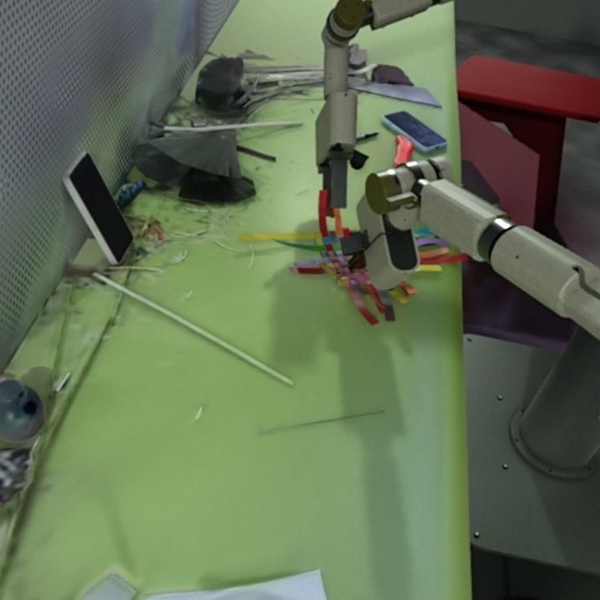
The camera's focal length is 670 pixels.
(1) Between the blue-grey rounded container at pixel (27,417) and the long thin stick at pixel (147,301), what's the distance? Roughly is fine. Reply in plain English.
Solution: roughly 27cm
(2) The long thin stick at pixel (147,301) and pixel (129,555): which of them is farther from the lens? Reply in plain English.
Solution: It's the long thin stick at pixel (147,301).
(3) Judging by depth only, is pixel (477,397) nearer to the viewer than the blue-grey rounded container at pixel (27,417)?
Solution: no
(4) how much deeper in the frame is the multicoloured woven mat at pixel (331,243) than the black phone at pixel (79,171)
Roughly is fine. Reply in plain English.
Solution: Roughly 18cm farther from the camera.
